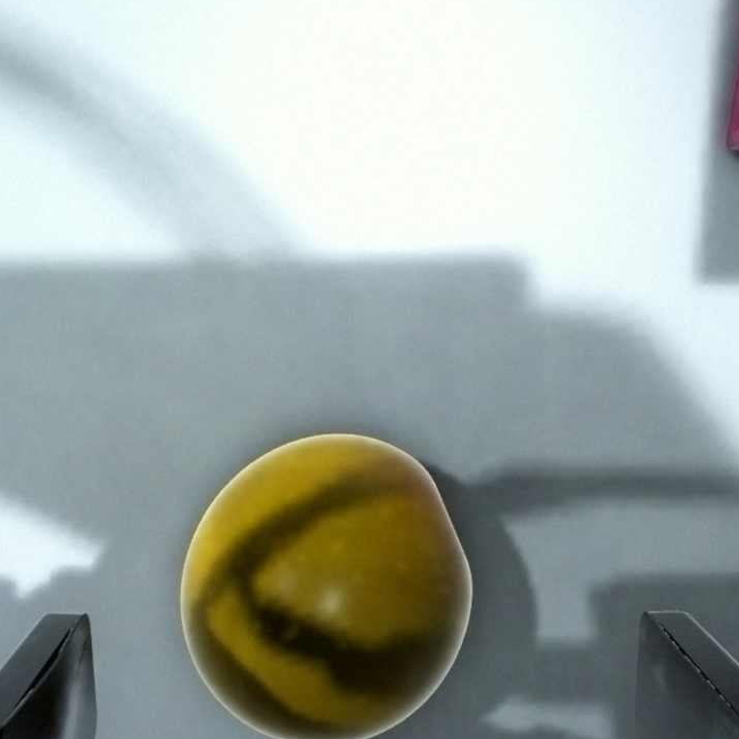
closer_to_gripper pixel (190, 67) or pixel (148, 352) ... pixel (148, 352)
